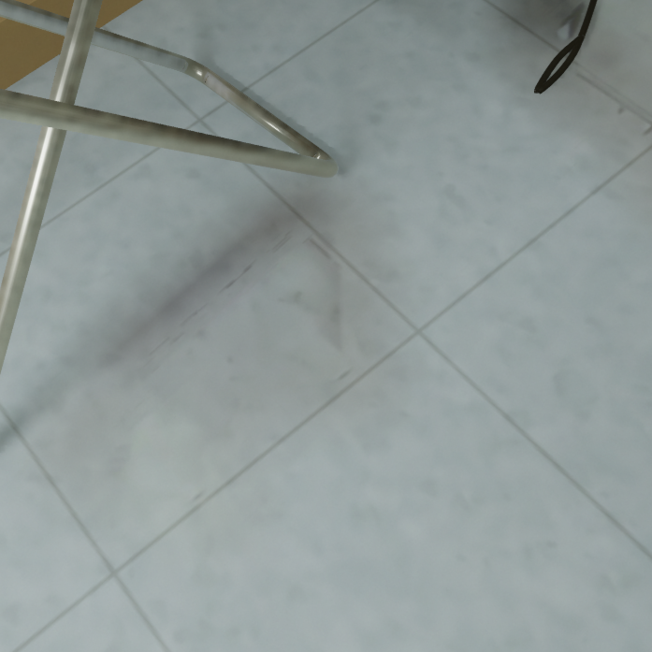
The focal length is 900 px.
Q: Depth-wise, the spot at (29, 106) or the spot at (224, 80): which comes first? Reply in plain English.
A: The spot at (29, 106) is in front.
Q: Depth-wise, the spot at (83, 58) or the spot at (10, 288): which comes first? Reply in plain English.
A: The spot at (83, 58) is in front.
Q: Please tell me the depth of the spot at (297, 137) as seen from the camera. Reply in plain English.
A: About 100.6 cm from the camera.
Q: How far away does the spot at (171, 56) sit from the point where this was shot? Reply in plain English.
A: About 102.3 cm from the camera.
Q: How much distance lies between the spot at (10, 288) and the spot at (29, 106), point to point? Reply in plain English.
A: Estimated: 19.4 cm.
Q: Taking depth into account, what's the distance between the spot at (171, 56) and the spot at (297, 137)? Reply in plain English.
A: Looks like 17.7 cm.
